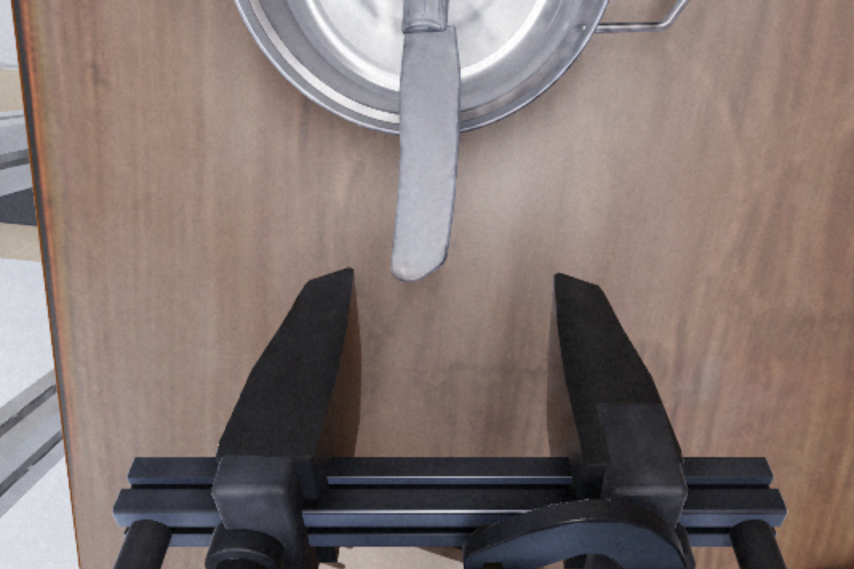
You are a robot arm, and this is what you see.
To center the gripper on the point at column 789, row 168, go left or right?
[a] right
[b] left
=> [a]
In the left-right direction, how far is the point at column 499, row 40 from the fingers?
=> Right: 13 mm.
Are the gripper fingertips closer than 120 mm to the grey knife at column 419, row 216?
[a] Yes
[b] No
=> [a]
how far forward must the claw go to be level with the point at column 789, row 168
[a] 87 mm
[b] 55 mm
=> [a]
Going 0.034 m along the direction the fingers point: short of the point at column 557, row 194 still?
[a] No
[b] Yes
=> [b]
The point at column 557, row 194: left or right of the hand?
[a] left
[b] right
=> [b]
